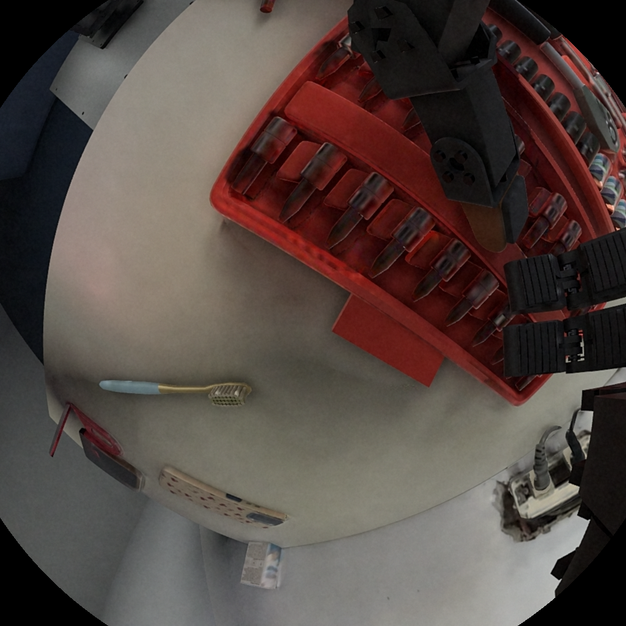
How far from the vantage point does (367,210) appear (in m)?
0.096

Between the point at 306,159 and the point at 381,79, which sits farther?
the point at 306,159

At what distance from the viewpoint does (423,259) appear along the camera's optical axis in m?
0.110

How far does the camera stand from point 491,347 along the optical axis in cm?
13.4

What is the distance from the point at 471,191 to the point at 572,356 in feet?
0.283

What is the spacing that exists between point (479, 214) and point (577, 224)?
8.7 centimetres

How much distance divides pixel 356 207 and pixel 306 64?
68 mm

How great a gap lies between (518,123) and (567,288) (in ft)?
0.265

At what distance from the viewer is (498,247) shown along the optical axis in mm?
84

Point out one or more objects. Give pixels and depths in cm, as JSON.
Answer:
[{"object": "dark phone", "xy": [93, 452], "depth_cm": 25.0}, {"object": "grey plug", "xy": [541, 461], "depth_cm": 15.5}, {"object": "bit socket", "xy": [284, 134], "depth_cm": 8.6}]

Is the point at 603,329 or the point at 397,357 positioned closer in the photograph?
the point at 603,329

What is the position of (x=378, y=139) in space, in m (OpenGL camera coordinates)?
(0.027, 0.072, -0.088)

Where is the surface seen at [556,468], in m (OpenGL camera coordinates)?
(0.268, -0.171, -0.153)

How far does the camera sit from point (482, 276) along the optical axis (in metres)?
0.107

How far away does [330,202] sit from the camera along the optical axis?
103 millimetres

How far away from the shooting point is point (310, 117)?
0.086 m

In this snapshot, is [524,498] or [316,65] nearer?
[316,65]

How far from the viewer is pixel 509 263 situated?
3.64 inches
